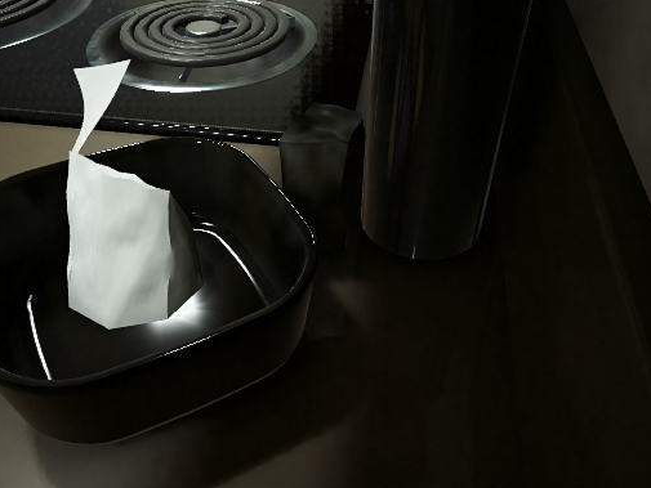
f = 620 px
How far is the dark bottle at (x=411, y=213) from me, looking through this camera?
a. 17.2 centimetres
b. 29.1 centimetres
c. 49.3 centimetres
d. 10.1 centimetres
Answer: b
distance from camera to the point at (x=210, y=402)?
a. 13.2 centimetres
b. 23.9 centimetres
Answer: b
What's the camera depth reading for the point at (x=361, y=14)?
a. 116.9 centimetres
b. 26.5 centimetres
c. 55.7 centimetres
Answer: c
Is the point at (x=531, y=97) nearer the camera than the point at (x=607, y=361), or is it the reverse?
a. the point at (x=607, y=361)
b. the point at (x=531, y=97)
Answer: a
